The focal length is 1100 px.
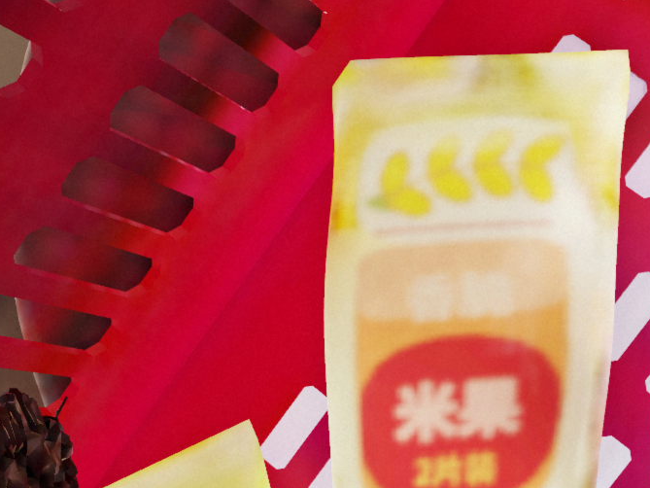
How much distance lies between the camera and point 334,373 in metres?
0.173

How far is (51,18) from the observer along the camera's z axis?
5.19 inches

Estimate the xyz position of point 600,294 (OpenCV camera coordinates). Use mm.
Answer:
(41, 7, 162)

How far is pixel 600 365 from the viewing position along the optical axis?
162 millimetres

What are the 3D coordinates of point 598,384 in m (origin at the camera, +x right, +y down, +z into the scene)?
(0.041, 0.021, 0.162)

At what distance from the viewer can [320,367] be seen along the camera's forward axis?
195 millimetres

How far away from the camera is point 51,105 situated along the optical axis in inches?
5.52

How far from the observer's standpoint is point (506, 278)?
160 mm

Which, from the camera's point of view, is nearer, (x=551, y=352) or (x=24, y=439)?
(x=24, y=439)

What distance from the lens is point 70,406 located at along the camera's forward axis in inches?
7.22

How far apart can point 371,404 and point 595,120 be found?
55 mm

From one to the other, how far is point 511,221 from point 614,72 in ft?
0.104

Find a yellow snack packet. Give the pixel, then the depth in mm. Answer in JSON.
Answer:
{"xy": [461, 348], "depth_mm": 162}

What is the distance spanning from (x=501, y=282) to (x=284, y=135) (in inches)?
1.83

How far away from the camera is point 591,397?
0.162 metres

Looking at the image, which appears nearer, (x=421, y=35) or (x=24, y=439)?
(x=24, y=439)

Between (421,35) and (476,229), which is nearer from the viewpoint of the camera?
(476,229)

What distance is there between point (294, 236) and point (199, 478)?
4.6 centimetres
